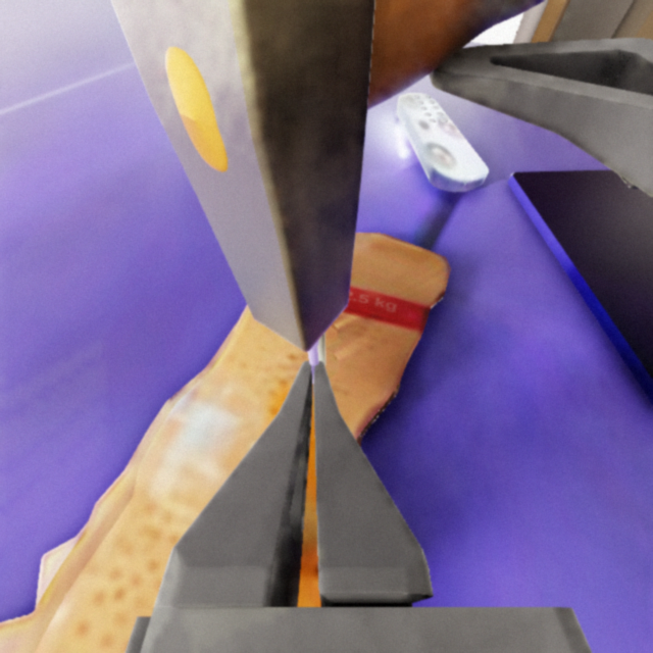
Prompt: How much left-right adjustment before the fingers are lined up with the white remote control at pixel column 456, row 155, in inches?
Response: Right: 5.2 inches.

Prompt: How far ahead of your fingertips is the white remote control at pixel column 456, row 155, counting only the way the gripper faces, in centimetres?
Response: 23.9 centimetres.

